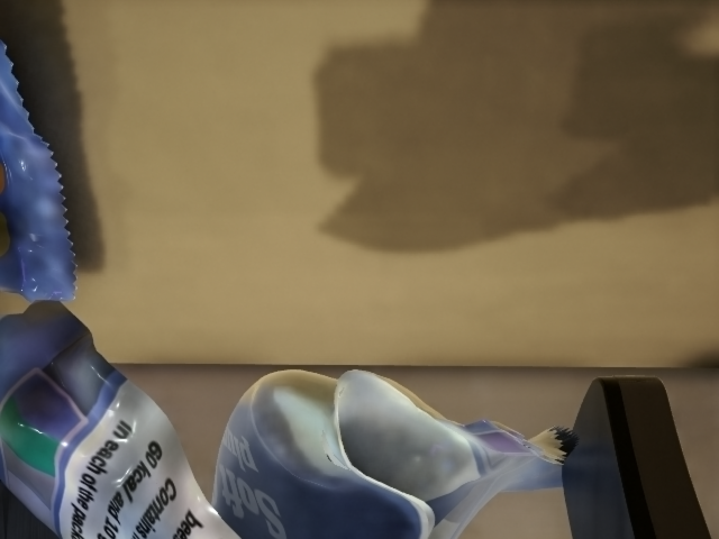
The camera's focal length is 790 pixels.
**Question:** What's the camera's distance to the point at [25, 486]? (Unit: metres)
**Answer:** I'd estimate 0.068 m.

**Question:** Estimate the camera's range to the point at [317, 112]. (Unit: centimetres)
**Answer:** 13.6 cm or so.

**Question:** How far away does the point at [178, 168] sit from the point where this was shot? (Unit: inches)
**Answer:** I'd say 5.7 in.

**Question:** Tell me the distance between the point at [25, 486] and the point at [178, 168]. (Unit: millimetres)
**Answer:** It comes to 85 mm.

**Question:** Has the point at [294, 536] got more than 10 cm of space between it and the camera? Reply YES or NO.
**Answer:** NO

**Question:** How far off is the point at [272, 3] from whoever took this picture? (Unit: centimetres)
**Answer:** 12.2 cm.

